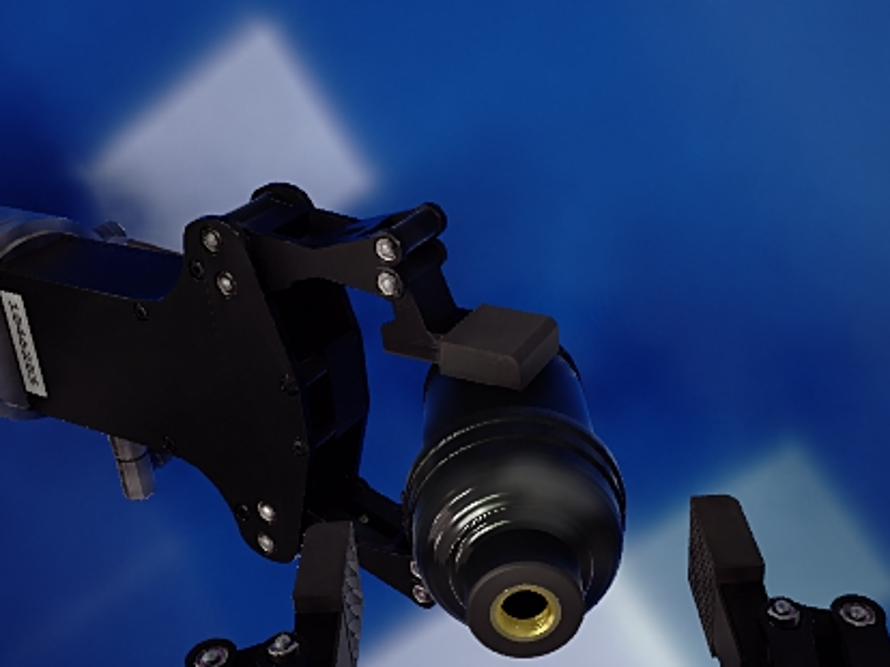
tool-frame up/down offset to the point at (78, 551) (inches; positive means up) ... -5.0
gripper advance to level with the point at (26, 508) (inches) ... 6.8
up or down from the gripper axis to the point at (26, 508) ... down
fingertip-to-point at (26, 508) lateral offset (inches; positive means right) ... -6.7
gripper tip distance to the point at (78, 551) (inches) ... 9.9
